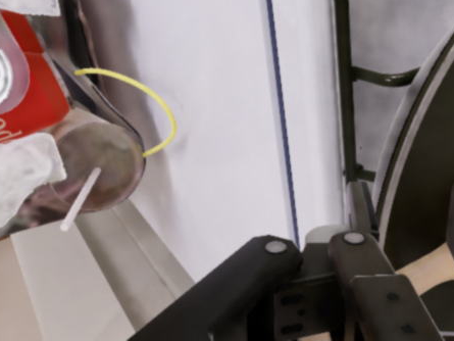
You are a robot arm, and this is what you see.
1. offset fingertips→the spot at [195, 36], gripper frame, all three axes
(Unit: cm) Just the number. Use signs: + is right and down and forward.
(-11.0, -3.2, 20.0)
2. Am I, at my fingertips, closer than 5 centimeters to the stove grate at [391, 81]? Answer yes or no.
No
3. Is the spot at [345, 152] on the left or right of the gripper as seen in the photo?
left
4. Please say distance from gripper finger tip until the spot at [3, 86]. (Unit: cm) Just the number.
32.4
